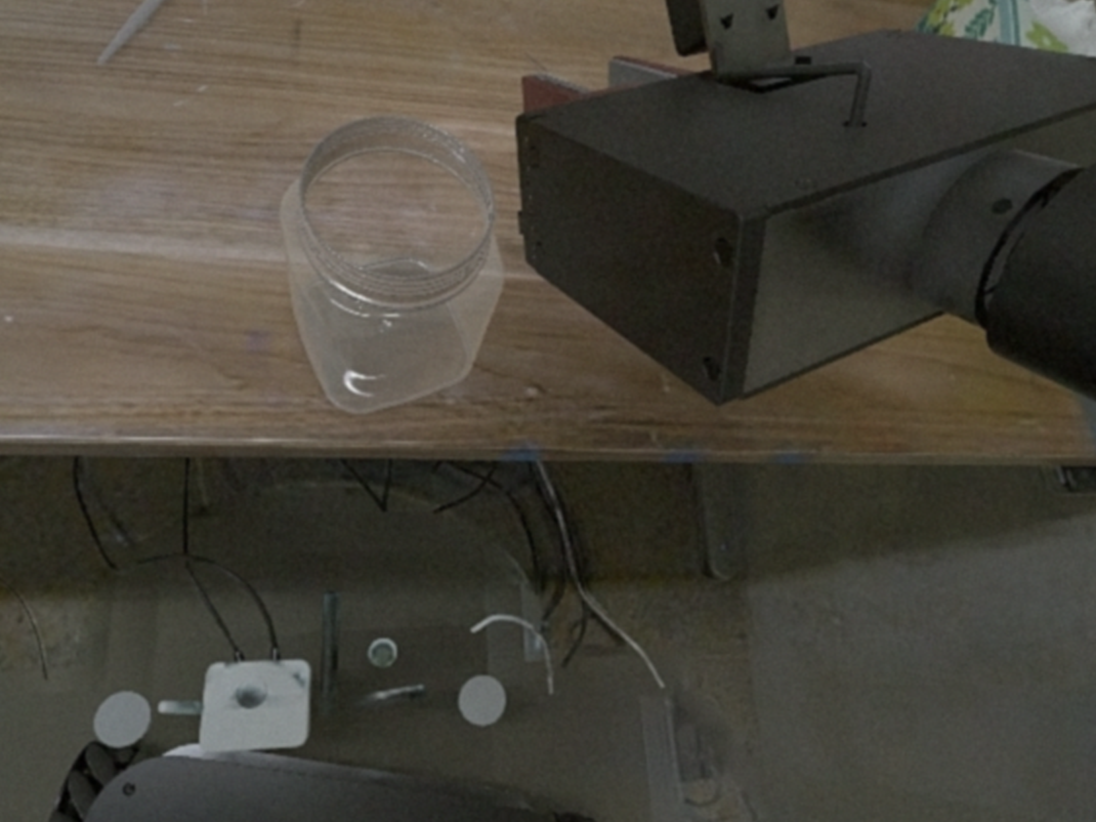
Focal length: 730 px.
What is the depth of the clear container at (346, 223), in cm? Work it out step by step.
Physical size: about 14.1 cm
Opposite edges: (374, 117), (414, 400)
Size in pixels = sqrt((414 - 374)^2 + (400 - 117)^2) = 286 px
Distance from the camera = focal length * physical size / size in pixels = 730 * 14.1 / 286 = 36.0 cm
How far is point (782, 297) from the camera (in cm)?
14.8
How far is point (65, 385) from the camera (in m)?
0.372
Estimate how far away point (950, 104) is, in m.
0.171
